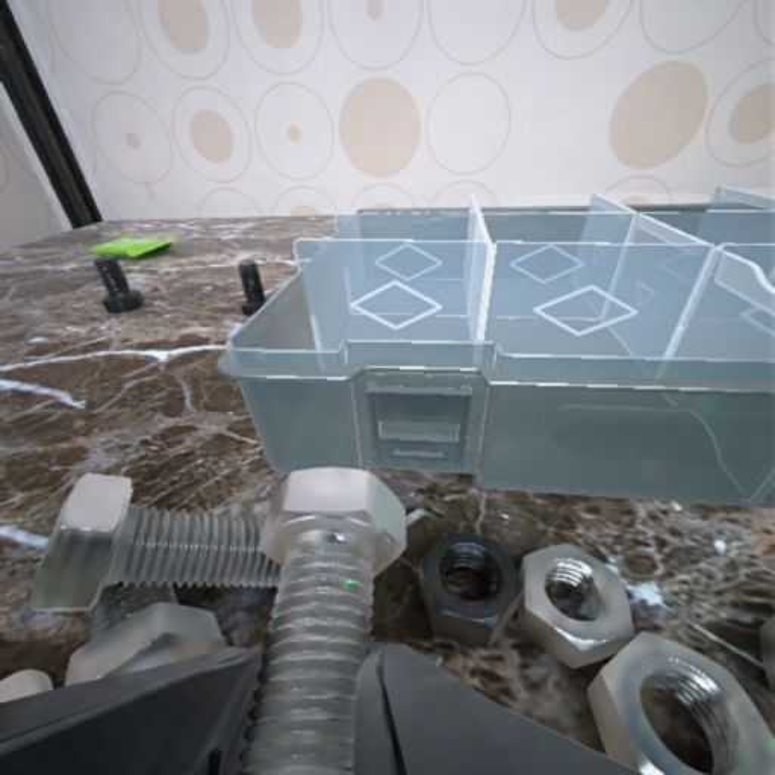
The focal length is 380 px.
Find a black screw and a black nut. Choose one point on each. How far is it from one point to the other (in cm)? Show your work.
Black screw: pixel (111, 277), depth ≈ 24.1 cm
Black nut: pixel (497, 571), depth ≈ 8.7 cm
Difference in the image plane ≈ 23.1 cm
Depth difference = 24.1 − 8.7 = 15.4 cm
Distance = √(difference in the image plane² + depth difference²) = √(23.1² + 15.4²) = 27.8 cm
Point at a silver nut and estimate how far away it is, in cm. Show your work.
Location: (551, 566)
Edges: (519, 622), (623, 587)
Size in pixels = √((623 − 519)² + (622 − 587)²) = 110 px
Physical size ≈ 2.4 cm
Depth = focal length × physical size / size in pixels = 380 × 2.4 / 110 = 8.3 cm
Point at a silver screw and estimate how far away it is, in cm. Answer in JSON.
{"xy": [214, 544], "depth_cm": 8.2}
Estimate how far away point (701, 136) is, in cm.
46.0
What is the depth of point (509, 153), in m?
0.488
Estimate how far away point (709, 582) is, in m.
0.094
